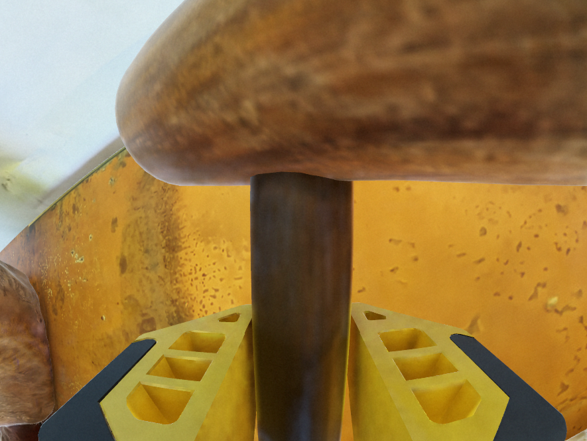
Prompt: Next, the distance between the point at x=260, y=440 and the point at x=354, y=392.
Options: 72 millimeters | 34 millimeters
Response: 34 millimeters

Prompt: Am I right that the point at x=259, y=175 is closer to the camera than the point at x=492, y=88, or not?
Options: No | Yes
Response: No

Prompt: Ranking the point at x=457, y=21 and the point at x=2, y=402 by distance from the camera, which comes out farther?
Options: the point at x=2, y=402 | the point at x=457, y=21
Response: the point at x=2, y=402

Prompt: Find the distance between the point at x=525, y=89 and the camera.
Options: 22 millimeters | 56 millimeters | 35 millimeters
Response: 22 millimeters

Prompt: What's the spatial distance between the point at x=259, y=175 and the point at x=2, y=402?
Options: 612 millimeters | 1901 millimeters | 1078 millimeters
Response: 612 millimeters

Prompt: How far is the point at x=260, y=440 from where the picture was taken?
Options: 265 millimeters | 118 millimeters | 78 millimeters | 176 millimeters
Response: 78 millimeters

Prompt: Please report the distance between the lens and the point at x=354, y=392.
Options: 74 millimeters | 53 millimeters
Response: 74 millimeters

